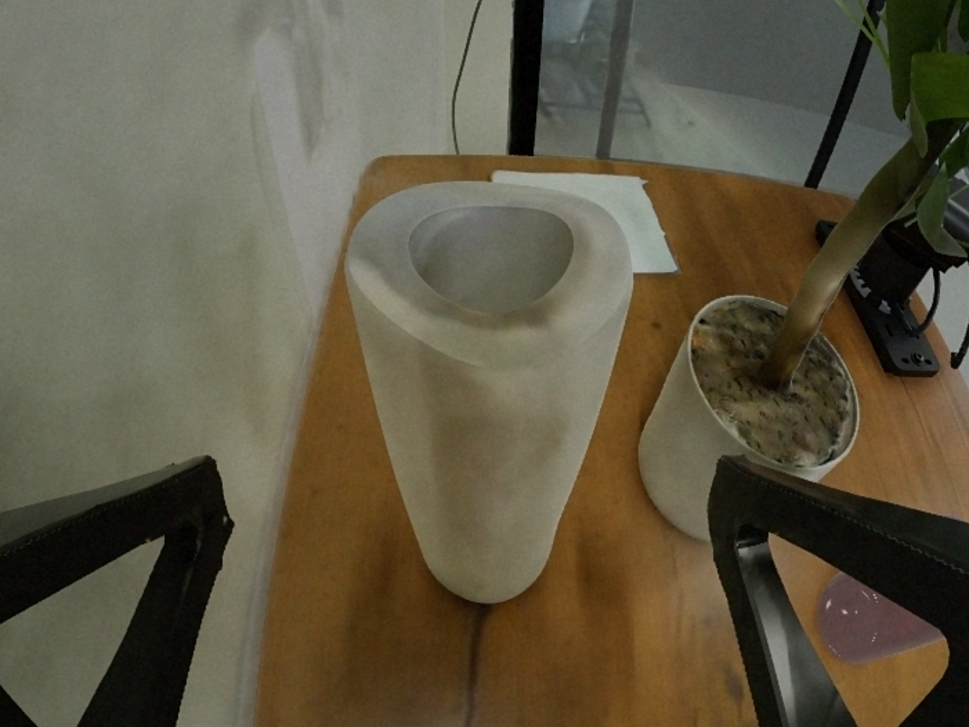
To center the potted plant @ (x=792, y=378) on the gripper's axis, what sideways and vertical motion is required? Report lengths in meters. right: 0.167 m, then down: 0.042 m
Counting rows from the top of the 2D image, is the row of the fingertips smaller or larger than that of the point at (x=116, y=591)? smaller
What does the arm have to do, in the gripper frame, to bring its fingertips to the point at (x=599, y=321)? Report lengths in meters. right: 0.030 m, then up: 0.019 m, then forward: 0.039 m
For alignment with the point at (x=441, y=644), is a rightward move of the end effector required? no
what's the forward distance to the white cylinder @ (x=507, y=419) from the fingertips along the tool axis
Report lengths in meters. 0.040 m
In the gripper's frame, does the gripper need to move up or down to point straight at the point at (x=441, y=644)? down
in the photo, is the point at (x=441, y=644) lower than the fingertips yes
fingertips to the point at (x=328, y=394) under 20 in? yes
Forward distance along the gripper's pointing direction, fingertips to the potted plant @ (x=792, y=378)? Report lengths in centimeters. 13.9 cm
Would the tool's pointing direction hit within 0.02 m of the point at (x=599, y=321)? no
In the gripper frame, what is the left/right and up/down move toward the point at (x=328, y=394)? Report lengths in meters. left: 0.095 m, then down: 0.100 m
